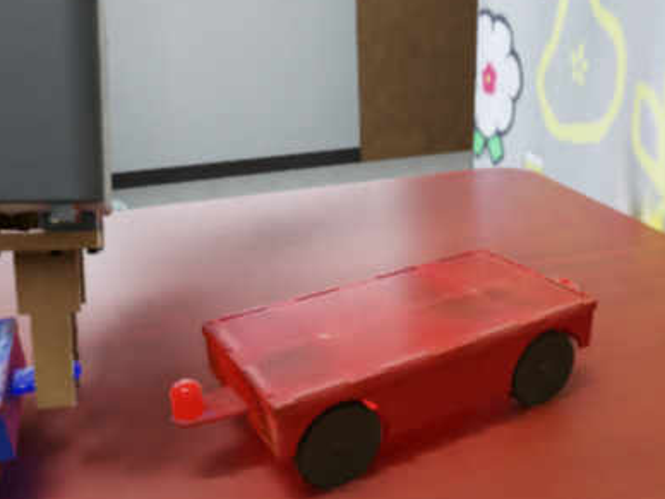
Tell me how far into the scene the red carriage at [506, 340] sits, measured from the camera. 273 millimetres
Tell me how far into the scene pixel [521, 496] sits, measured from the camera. 247 millimetres
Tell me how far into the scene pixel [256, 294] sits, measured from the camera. 423 millimetres
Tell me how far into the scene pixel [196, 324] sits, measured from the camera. 388 millimetres
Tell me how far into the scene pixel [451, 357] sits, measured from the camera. 261 millimetres
